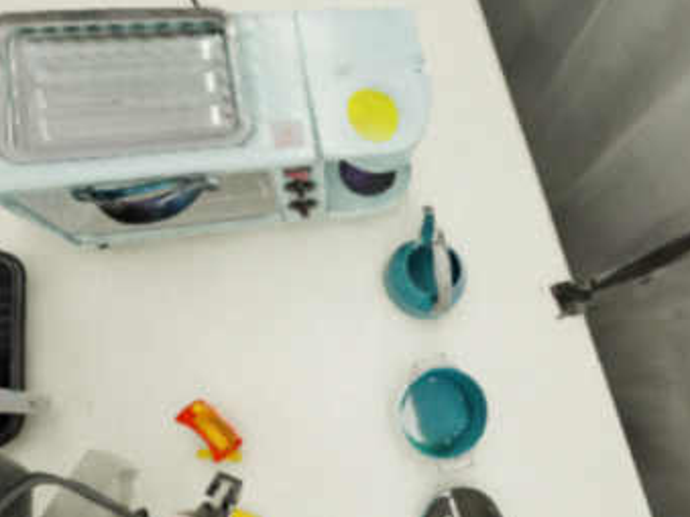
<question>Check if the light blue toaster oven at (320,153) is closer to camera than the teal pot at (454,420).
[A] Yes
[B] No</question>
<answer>A</answer>
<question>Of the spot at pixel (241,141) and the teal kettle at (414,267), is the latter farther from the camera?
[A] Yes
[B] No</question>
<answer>A</answer>
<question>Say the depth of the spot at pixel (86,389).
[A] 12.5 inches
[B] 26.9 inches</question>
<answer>B</answer>
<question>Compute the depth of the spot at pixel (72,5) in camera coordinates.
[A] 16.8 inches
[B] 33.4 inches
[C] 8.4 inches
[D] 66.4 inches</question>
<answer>B</answer>
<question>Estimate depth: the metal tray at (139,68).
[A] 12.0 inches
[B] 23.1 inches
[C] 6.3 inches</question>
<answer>B</answer>
